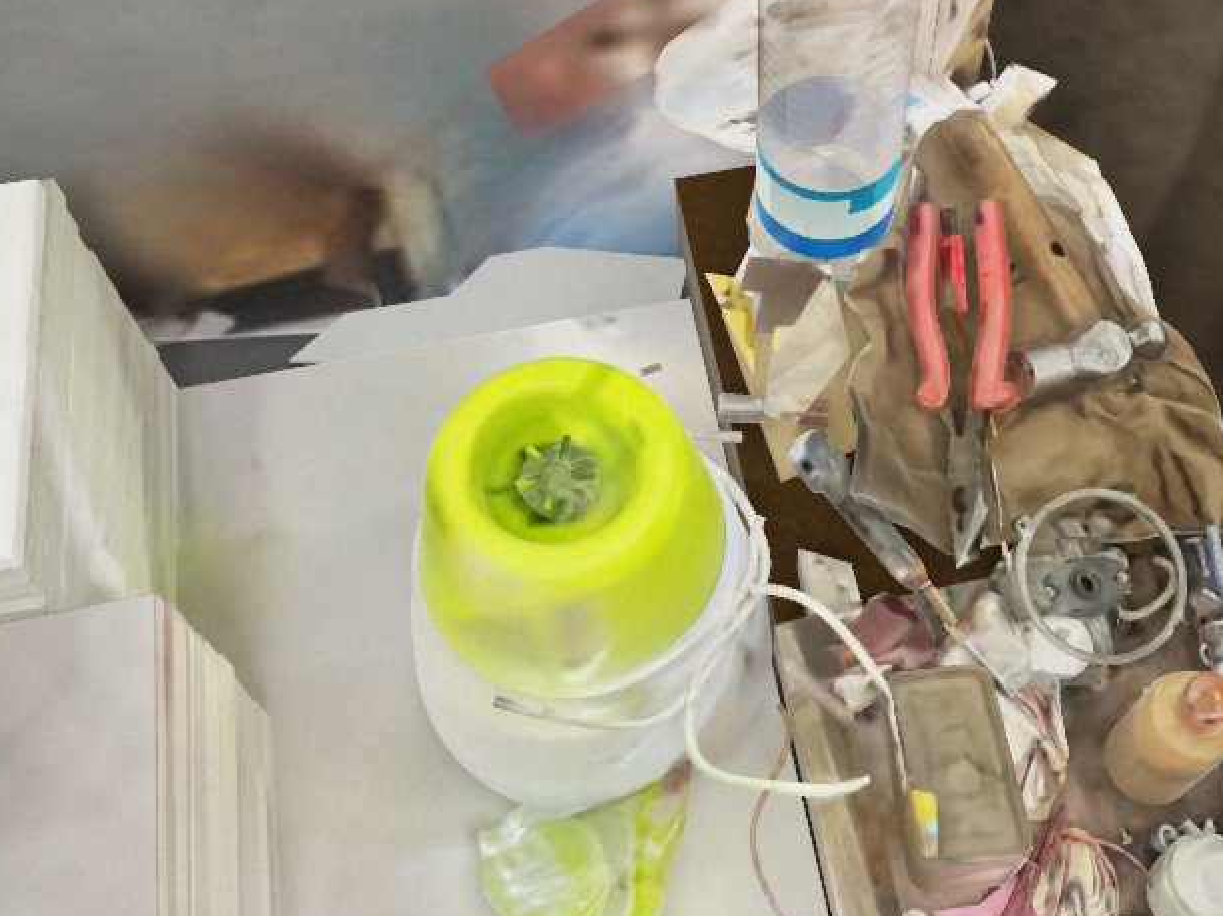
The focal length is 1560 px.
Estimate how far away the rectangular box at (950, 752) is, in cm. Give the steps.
True size ≈ 10.3 cm
Edge pixels: (934, 667), (976, 887)
Size in the image = √((976 - 934)² + (887 - 667)²) = 224 px
Distance = focal length × true size / size in the image = 1560 × 10.3 / 224 = 71.7 cm
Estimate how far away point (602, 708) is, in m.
0.743
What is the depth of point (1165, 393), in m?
0.861
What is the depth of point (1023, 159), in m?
0.960
